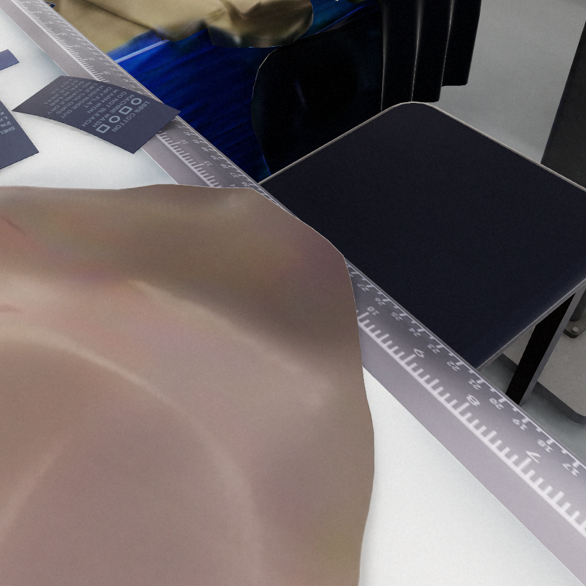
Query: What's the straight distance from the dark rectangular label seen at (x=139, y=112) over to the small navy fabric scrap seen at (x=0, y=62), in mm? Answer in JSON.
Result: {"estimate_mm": 131}
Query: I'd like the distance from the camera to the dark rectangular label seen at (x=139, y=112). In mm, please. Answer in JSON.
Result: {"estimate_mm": 298}
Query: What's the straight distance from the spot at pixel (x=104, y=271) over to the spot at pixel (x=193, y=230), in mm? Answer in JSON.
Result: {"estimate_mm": 45}
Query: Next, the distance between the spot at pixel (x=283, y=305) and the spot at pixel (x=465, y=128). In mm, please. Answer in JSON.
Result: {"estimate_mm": 598}
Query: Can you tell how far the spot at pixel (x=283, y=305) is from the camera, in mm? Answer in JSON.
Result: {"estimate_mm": 208}
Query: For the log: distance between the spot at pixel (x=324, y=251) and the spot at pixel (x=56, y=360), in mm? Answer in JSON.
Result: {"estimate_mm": 111}
